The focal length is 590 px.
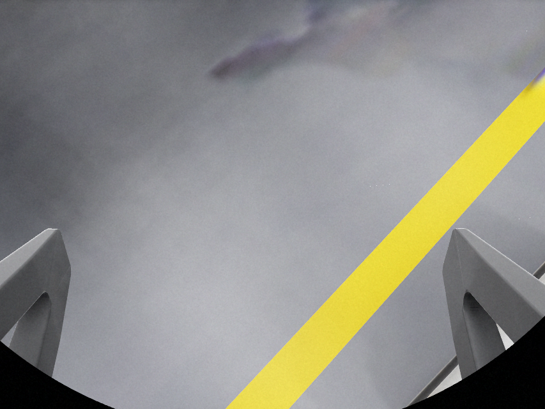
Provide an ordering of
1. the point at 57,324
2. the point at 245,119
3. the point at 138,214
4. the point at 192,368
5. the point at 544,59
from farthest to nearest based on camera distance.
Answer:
the point at 544,59 > the point at 245,119 > the point at 138,214 > the point at 192,368 > the point at 57,324

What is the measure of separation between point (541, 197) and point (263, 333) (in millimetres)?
599

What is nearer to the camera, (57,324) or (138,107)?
(57,324)

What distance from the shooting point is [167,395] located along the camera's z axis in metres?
0.978

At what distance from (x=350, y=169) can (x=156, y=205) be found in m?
0.387

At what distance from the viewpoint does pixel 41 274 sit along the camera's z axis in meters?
0.122

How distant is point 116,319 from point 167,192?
26.2 centimetres

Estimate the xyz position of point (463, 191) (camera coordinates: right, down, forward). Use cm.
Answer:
(37.1, -2.5, 115.9)

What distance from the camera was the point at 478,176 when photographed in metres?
1.174

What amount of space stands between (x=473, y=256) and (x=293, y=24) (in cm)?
128.7

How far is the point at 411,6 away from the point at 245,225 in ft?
2.198

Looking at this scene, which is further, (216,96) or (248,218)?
(216,96)

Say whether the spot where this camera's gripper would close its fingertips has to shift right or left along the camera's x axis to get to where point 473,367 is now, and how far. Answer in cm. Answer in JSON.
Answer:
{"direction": "right", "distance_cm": 4.6}

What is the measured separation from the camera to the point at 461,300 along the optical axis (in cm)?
13.0

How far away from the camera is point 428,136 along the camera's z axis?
1.215 m

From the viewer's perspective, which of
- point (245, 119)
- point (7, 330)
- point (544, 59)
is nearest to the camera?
point (7, 330)

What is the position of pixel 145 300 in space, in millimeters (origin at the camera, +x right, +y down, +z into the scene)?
(-226, 171, 1048)

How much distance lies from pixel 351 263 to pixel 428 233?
0.527 feet

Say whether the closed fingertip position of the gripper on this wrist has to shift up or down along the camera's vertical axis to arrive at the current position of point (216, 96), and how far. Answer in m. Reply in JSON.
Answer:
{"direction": "up", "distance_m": 0.239}

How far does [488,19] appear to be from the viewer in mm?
1358

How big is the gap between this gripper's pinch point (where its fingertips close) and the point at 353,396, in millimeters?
910

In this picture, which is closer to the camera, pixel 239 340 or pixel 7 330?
pixel 7 330

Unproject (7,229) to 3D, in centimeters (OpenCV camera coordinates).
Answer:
(-49.9, 4.6, 110.3)

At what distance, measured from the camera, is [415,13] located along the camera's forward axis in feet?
4.471

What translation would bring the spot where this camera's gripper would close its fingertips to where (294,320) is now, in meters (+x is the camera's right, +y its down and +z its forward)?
(0.043, 0.193, 0.899)

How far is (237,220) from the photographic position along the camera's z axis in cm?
112.1

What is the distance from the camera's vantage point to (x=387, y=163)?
118.4cm
